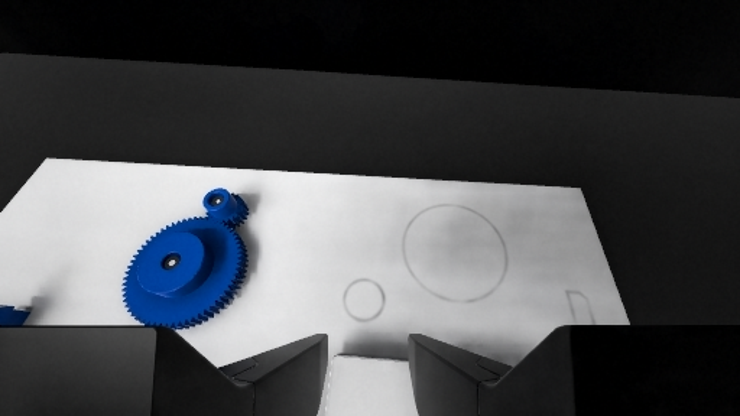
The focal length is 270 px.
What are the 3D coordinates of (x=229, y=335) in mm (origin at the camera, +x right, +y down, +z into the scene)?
(-73, 66, 141)

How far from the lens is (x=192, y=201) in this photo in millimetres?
182

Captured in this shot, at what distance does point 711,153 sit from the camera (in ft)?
0.68

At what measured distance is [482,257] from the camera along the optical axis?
161 mm

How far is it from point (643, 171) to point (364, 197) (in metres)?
0.20

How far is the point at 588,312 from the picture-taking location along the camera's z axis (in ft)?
0.48

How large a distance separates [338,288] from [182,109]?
0.21 m

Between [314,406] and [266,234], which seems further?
[266,234]

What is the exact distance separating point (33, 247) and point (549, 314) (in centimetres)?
30.4

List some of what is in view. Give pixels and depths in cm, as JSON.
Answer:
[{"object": "blue disc", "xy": [208, 280], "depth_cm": 14.5}]

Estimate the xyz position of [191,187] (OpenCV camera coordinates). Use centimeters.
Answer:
(-12.3, -1.4, 18.7)

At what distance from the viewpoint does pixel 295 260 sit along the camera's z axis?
6.34 inches

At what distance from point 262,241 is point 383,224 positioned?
0.248 feet

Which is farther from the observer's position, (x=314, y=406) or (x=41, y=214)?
(x=41, y=214)

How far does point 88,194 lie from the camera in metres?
0.18

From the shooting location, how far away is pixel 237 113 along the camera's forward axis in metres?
0.23

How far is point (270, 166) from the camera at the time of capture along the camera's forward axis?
203 mm

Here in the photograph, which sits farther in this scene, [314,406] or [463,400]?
[314,406]
